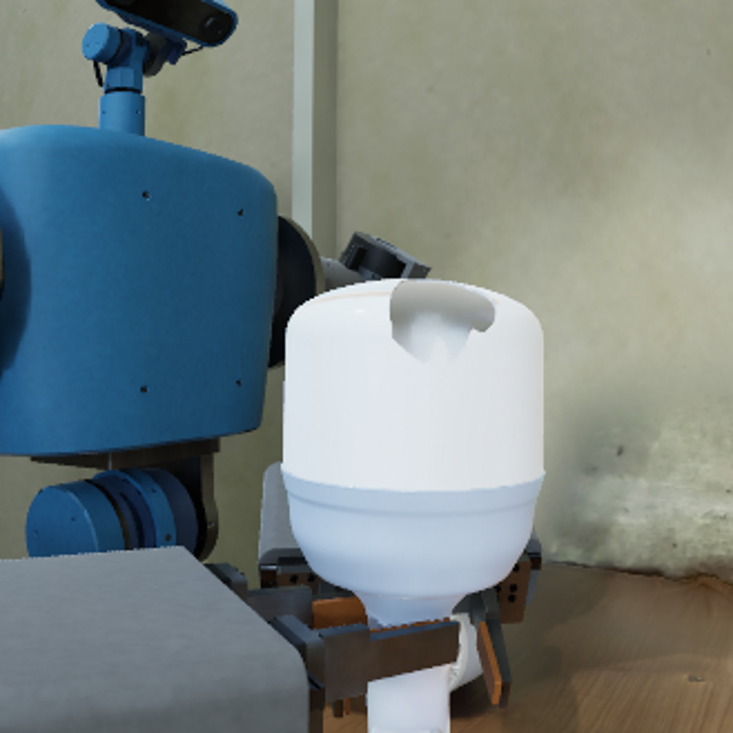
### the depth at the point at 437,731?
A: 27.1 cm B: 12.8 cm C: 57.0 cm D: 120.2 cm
A

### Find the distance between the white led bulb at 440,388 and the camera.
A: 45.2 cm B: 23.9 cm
B

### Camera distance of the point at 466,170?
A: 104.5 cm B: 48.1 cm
A

